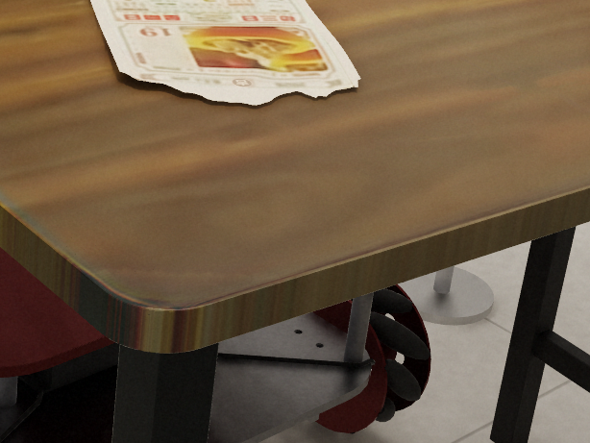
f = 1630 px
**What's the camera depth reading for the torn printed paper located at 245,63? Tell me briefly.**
About 0.846 m.

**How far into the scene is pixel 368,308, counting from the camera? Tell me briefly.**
Roughly 1.649 m from the viewpoint.

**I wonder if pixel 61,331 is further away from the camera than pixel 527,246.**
No

